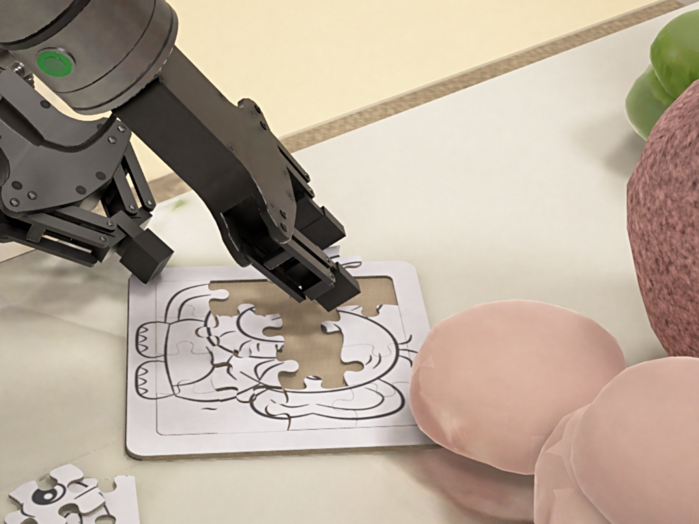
What's the z-distance of the spot at (278,320) from the camera, in centimeters?
Looks like 73.1 centimeters.

Give the 3D distance separating the spot at (278,320) and the spot at (648,417). Report lengths in centimeters.
Close to 22.9 centimeters.

Compared with the spot at (648,417), is the spot at (295,361) closer to the camera? Answer yes or no.
no

For the spot at (644,83) and the spot at (401,340), which is farther from the camera?
the spot at (644,83)

Camera-to-spot at (245,434) range, in centimeters?
About 66.5 centimeters from the camera.

need distance the spot at (295,361) to the spot at (401,340)
Report lengths in centimeters.
Straight line: 5.1 centimeters.

